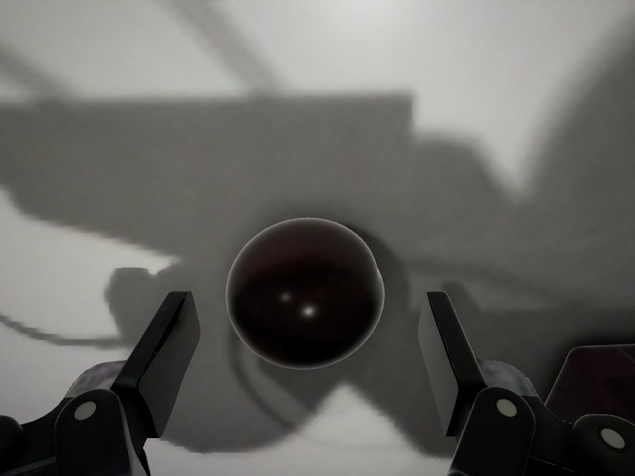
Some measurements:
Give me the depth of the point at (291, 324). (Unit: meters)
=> ~0.101 m.
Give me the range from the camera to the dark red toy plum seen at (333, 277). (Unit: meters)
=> ~0.103 m.
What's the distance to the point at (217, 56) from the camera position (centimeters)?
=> ~11.2 cm.
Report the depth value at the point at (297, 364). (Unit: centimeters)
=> ~11.0 cm.
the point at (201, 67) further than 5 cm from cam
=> Yes.
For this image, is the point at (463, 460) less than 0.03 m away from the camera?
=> No.
